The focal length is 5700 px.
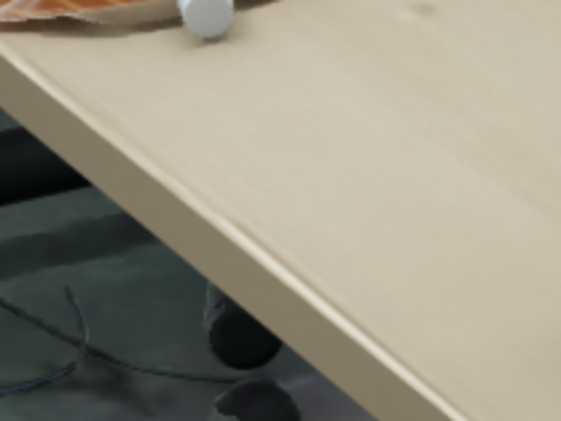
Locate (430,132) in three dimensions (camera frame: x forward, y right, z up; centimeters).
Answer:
(180.5, 4.8, 2.5)

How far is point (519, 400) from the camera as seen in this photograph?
1.620m

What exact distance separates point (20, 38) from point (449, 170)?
20.8 centimetres

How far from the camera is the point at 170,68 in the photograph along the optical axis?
1.882 metres

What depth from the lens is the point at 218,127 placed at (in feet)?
6.007

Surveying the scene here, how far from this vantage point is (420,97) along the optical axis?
183.2 centimetres

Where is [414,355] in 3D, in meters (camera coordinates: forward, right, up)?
(1.657, 0.039, -0.042)

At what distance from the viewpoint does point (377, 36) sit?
6.184 feet

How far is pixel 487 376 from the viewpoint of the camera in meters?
1.637

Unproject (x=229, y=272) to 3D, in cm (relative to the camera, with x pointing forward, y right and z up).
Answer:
(176.2, -1.6, -1.9)

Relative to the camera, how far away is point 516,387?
162.8 centimetres

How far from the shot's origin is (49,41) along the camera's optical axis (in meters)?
1.918

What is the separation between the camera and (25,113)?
1.909m
